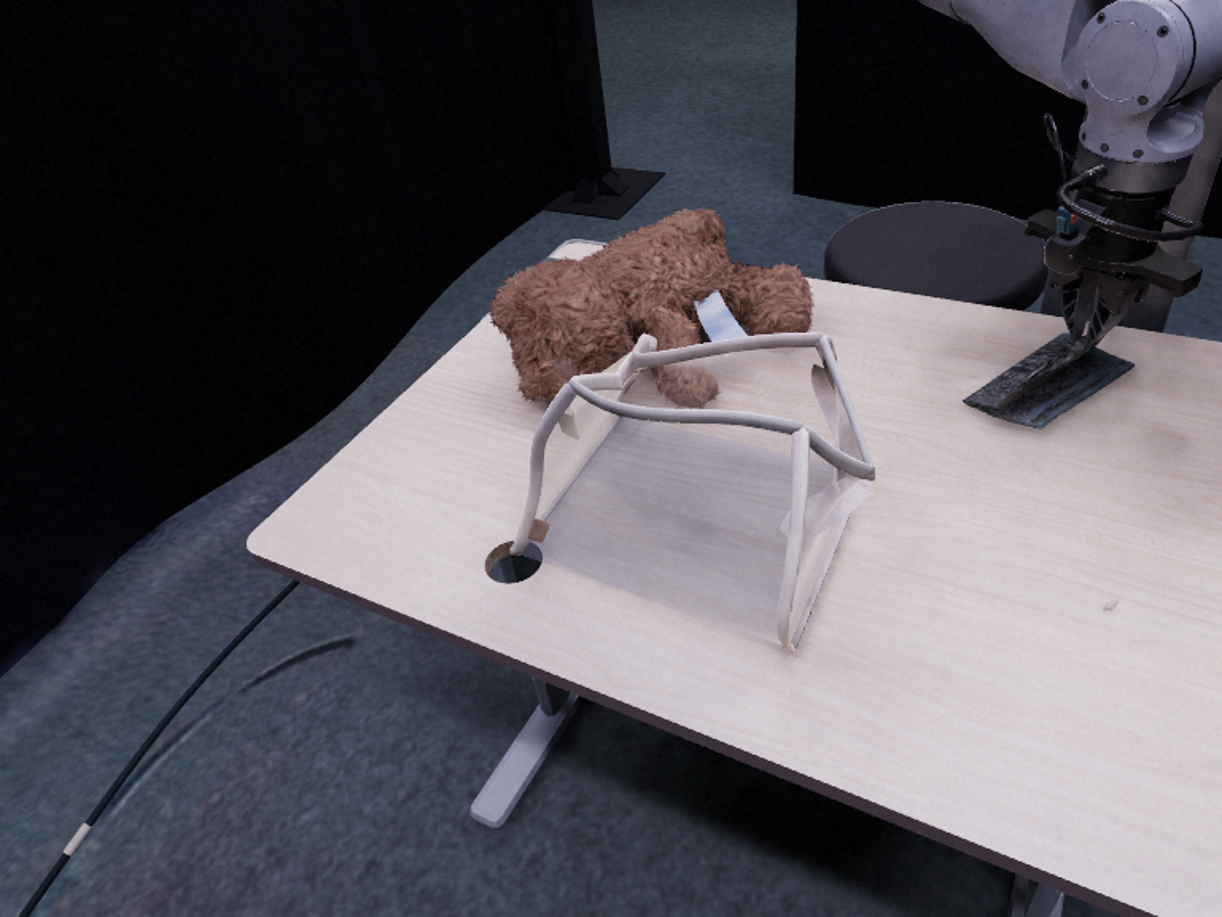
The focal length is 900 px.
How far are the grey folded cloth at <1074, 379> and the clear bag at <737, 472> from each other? 45.3 centimetres
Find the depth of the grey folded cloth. 84.4 centimetres
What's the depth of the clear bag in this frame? 57.5 centimetres
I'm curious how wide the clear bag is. 21.9 centimetres
